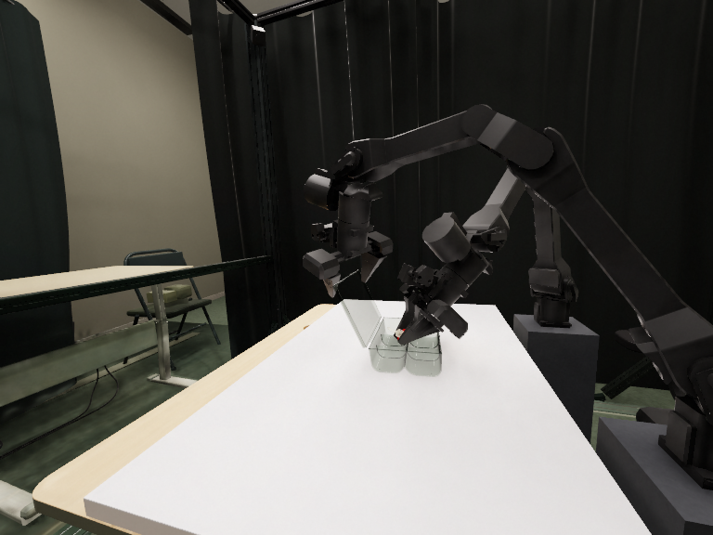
Input: In this picture, how far from the camera is the point at (563,134)? Use m. Format: JSON
Output: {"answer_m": 1.50}
Input: I'd like the distance from the camera to the point at (619,150). Use m. Format: JSON
Output: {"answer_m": 1.43}
Input: For the point at (401,232) and the point at (45,526), which is farther from the camera? Format: JSON
Output: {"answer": "point at (401,232)"}
Input: What's the straight distance from the point at (45,526) over to the point at (470,275)? Use m. Format: JSON
Output: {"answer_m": 1.47}
Input: Which is at a greater distance from the camera, the point at (470,275) or the point at (620,241)? Format: JSON
Output: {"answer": "point at (470,275)"}
Input: From the camera, how far is the point at (578,61)? Use m. Format: JSON
Output: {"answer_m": 1.42}
Input: Let me check the distance from the point at (578,61) to the point at (620,241). Use m. Format: JSON
Output: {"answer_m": 1.70}
